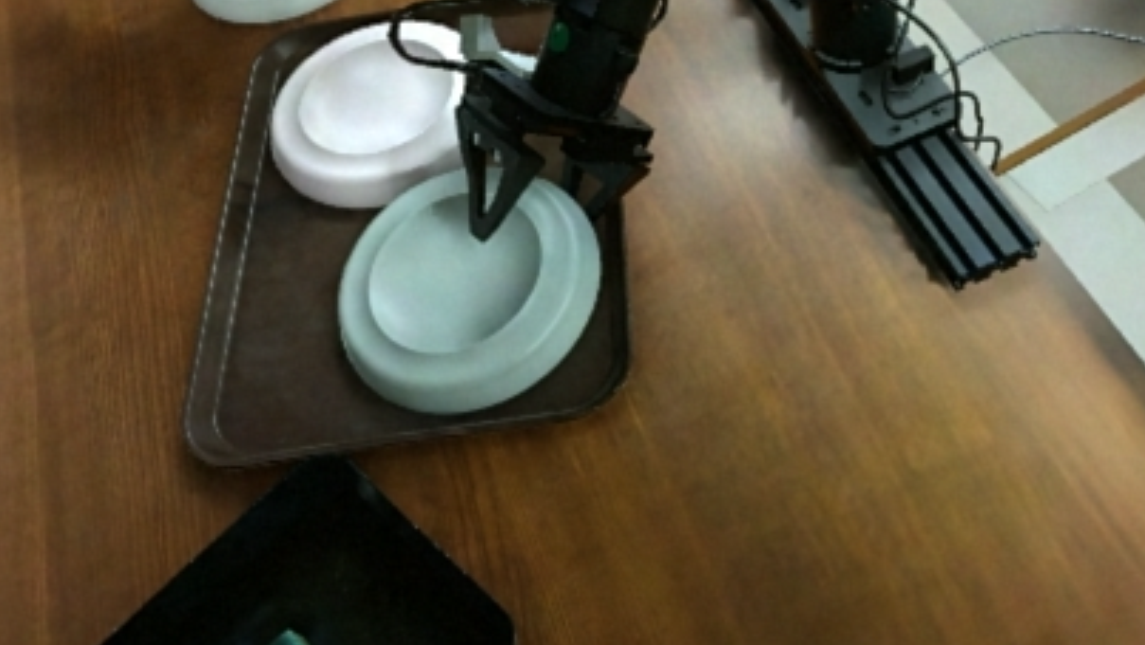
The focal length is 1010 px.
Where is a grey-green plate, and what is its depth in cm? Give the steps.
Location: (447, 356)
Edges: (372, 386), (565, 193)
Span in pixels = sqrt((565 - 372)**2 + (386 - 193)**2) = 273 px
True span ~ 17.7 cm
Depth = focal length * true span / span in pixels = 1010 * 17.7 / 273 = 65.5 cm
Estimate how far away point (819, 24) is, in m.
0.697
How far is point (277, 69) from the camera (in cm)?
83.4
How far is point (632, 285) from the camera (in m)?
0.691
